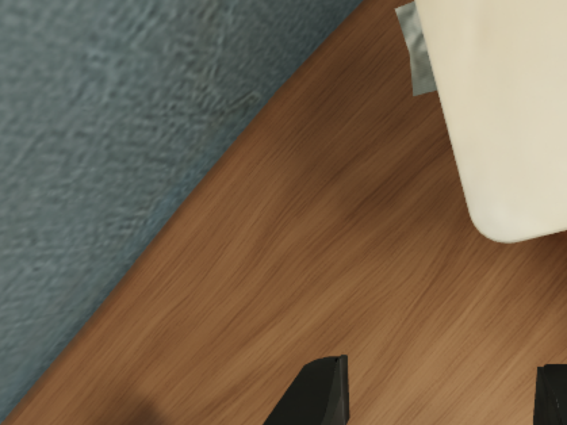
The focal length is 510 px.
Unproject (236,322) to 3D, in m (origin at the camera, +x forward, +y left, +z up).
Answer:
(0.260, 0.018, -0.053)

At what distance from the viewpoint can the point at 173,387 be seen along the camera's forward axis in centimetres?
27.4

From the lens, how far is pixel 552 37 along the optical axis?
107 mm

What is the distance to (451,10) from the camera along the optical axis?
0.392 ft

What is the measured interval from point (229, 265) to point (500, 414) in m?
0.144

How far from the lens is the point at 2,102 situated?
191 millimetres

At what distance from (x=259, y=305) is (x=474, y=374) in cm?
10.6

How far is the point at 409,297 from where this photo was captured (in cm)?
22.0

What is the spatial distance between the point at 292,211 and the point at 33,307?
130 millimetres

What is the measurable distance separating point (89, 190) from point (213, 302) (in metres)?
0.073

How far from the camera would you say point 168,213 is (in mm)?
295

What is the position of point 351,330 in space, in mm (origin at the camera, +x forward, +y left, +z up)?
(232, -33, -54)

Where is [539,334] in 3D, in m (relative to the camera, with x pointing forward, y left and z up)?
(0.192, -0.107, -0.052)

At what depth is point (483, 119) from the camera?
11.4 cm

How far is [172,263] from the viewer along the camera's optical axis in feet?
0.916

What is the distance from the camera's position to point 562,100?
10.5 centimetres
